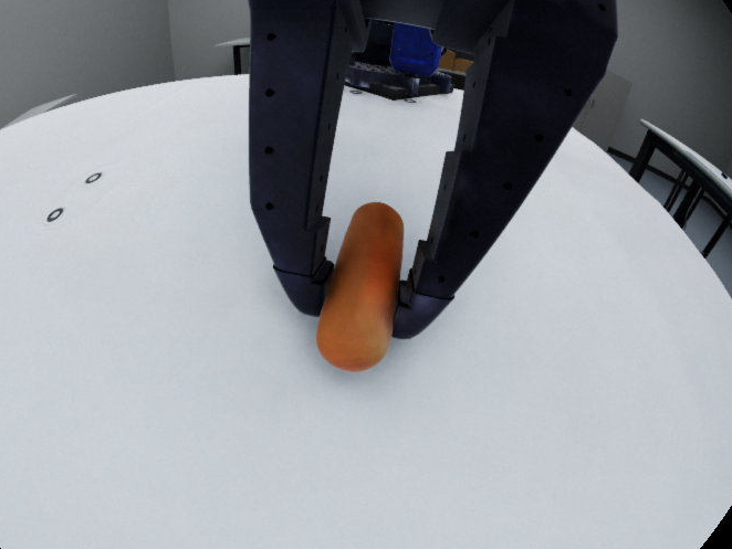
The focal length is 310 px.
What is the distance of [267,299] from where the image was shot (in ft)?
0.264

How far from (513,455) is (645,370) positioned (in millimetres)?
63

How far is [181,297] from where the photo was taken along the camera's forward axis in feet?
0.253

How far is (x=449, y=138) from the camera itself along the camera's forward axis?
17.6 centimetres

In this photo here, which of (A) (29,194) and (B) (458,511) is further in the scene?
(A) (29,194)

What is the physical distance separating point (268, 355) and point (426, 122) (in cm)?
18.6

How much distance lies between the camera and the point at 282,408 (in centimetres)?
6.1

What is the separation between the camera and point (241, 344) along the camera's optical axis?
71 mm

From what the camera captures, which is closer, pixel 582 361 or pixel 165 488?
pixel 165 488

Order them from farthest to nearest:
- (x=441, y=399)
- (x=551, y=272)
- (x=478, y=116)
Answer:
(x=551, y=272), (x=441, y=399), (x=478, y=116)

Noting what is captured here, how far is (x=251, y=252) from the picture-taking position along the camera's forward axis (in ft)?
0.302

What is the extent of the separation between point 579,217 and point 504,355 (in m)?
0.104

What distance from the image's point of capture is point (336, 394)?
0.065 meters

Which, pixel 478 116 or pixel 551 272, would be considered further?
pixel 551 272

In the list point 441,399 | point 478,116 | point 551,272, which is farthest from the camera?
point 551,272

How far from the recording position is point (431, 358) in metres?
0.074

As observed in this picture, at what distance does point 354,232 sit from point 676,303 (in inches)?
6.11

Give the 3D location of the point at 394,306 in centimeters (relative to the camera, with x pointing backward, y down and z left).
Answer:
(-6.3, 0.7, -0.6)

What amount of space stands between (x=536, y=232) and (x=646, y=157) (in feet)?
5.249

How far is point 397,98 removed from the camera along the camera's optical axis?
0.226 meters

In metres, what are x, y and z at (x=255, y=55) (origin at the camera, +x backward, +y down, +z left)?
(-0.041, -0.036, 0.018)

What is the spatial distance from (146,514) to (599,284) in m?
0.154

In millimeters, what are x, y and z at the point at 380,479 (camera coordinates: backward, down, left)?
(-53, 41, -3)
